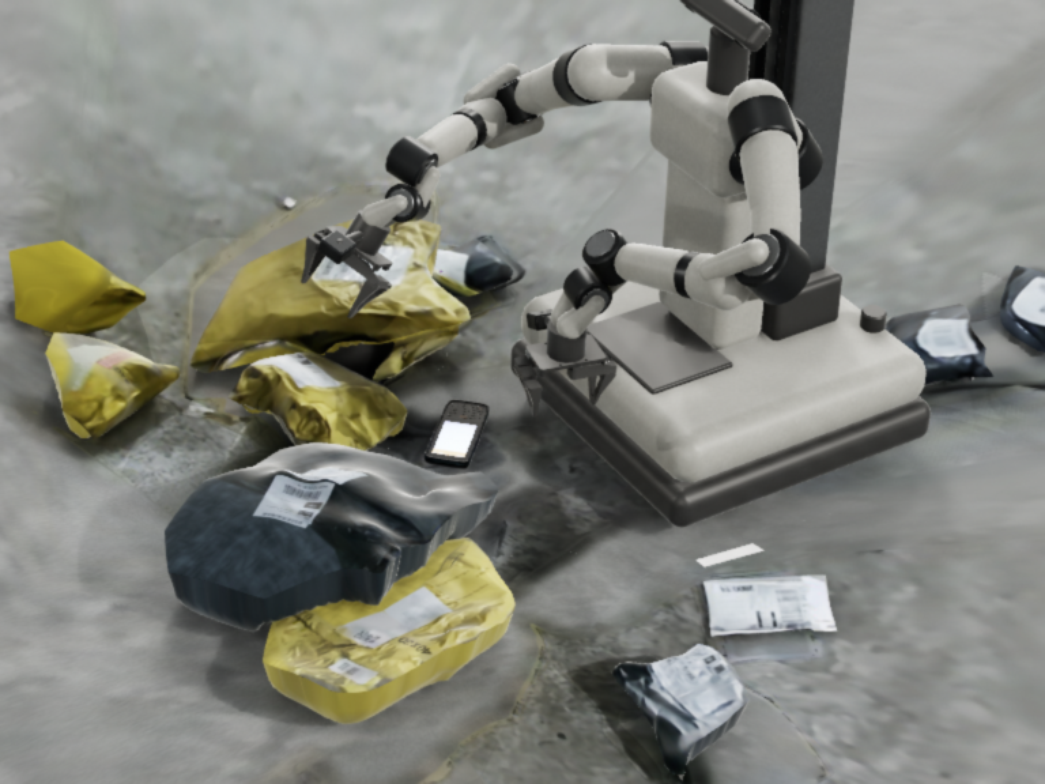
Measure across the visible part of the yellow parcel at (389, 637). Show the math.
Real size ≈ 36.7 cm
Edges: (277, 690), (505, 583)
Size in the image = √((505 − 277)² + (690 − 583)²) = 252 px
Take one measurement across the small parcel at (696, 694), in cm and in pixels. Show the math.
Real size ≈ 14.3 cm
Edges: (649, 722), (736, 672)
Size in the image = √((736 − 649)² + (722 − 672)²) = 100 px
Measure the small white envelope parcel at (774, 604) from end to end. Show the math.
Real size ≈ 17.6 cm
Edges: (709, 608), (829, 602)
Size in the image = √((829 − 709)² + (608 − 602)²) = 120 px
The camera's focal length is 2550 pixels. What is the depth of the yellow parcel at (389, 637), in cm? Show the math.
Distance from the camera = focal length × real size ÷ size in the image = 2550 × 36.7 ÷ 252 = 371.4 cm
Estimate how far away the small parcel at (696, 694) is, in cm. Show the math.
Distance from the camera = focal length × real size ÷ size in the image = 2550 × 14.3 ÷ 100 = 364.6 cm
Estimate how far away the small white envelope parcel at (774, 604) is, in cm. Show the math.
Distance from the camera = focal length × real size ÷ size in the image = 2550 × 17.6 ÷ 120 = 374.0 cm
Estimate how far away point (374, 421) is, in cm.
397.7
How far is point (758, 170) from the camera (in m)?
3.449
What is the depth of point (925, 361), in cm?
413.5
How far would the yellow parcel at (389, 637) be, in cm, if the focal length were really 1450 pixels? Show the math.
Distance from the camera = focal length × real size ÷ size in the image = 1450 × 36.7 ÷ 252 = 211.2 cm
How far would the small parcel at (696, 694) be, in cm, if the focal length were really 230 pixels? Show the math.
Distance from the camera = focal length × real size ÷ size in the image = 230 × 14.3 ÷ 100 = 32.9 cm
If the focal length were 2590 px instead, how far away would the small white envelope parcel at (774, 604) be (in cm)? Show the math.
Distance from the camera = focal length × real size ÷ size in the image = 2590 × 17.6 ÷ 120 = 379.9 cm
